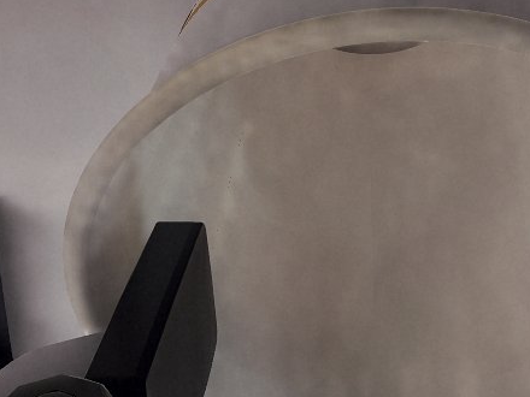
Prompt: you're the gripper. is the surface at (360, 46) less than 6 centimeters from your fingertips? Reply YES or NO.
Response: NO

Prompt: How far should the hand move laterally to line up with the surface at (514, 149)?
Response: The left/right displacement of the surface at (514, 149) relative to the tool tip is 2.7 centimeters right.

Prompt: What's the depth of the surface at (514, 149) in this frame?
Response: As far as I can tell, the surface at (514, 149) is 17.3 centimeters from the camera.

